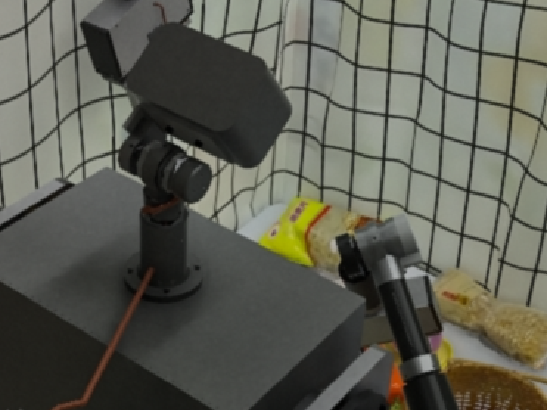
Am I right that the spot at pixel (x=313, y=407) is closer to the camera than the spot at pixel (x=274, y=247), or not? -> yes
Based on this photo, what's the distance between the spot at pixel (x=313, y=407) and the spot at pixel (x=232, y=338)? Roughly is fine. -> The direct distance between the spot at pixel (x=313, y=407) and the spot at pixel (x=232, y=338) works out to 9 centimetres.
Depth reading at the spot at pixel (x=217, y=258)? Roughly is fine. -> The spot at pixel (x=217, y=258) is at a depth of 102 centimetres.
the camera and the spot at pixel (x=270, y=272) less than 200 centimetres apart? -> yes
